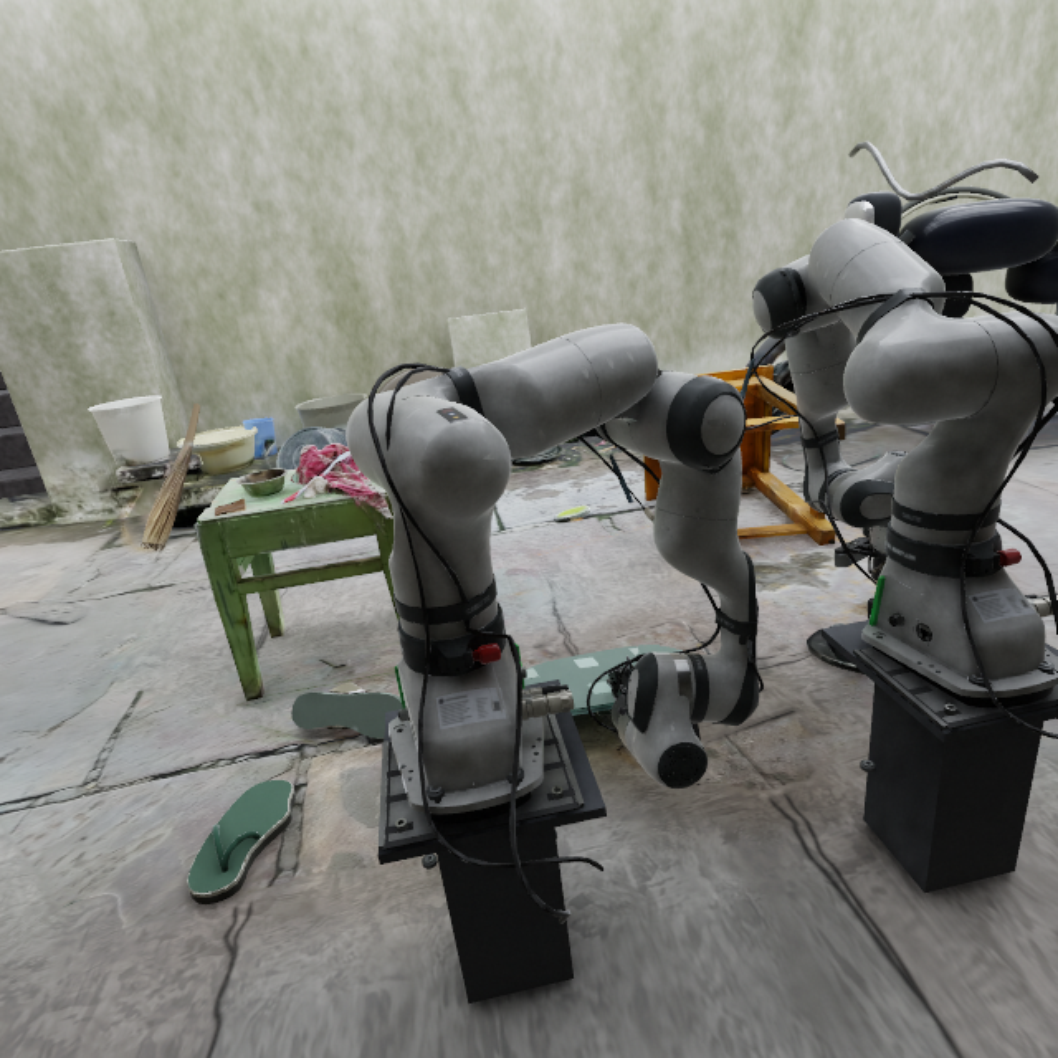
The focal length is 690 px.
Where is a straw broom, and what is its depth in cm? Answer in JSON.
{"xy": [164, 519], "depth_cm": 249.5}
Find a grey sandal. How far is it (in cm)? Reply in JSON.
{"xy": [331, 706], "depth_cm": 138.3}
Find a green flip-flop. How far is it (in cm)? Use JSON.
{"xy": [240, 834], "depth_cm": 113.0}
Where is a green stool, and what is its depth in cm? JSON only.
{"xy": [331, 523], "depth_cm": 143.5}
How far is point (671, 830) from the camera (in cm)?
106.5
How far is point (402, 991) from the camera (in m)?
0.874
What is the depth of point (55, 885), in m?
1.102
